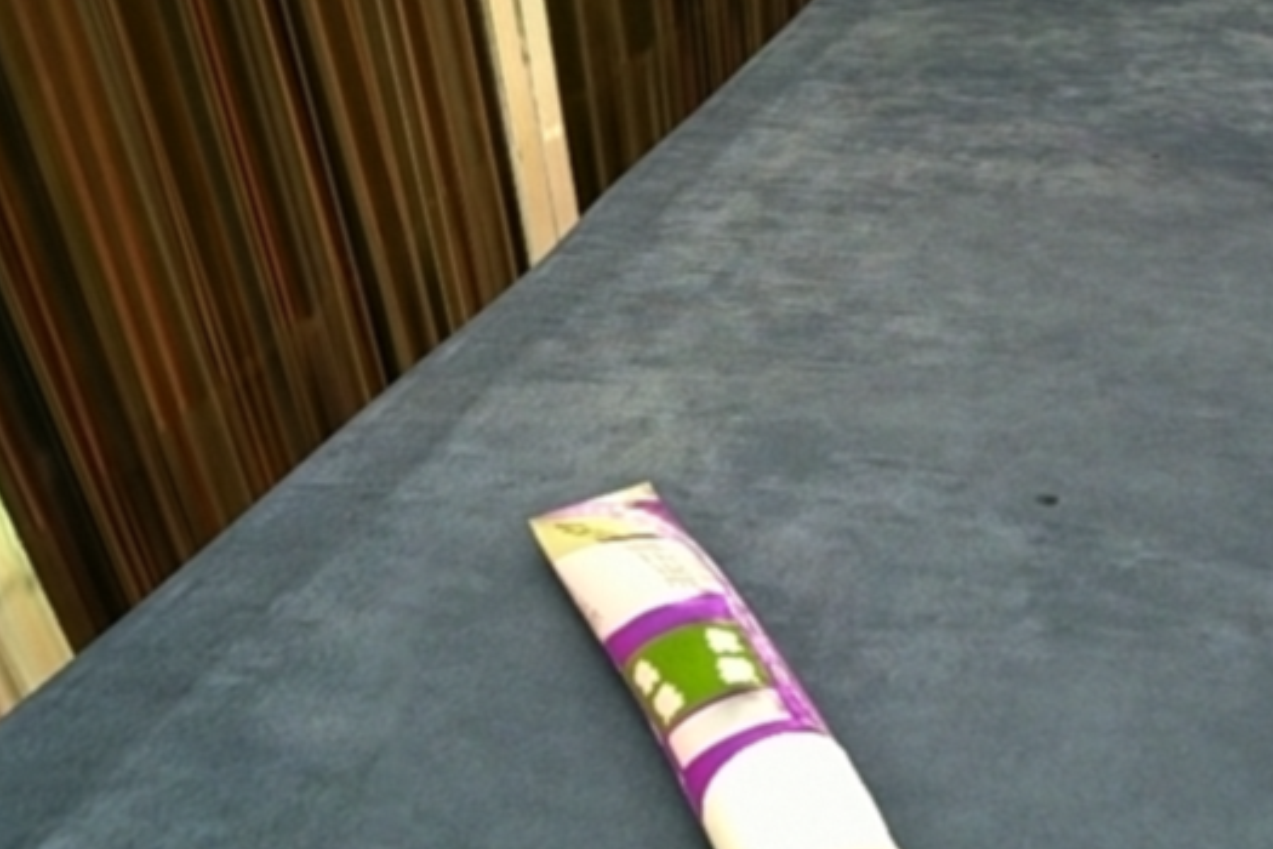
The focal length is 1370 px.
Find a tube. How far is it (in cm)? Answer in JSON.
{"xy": [699, 629], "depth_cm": 30.4}
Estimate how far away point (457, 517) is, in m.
0.403
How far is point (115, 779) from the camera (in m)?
0.327
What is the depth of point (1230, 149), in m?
0.566
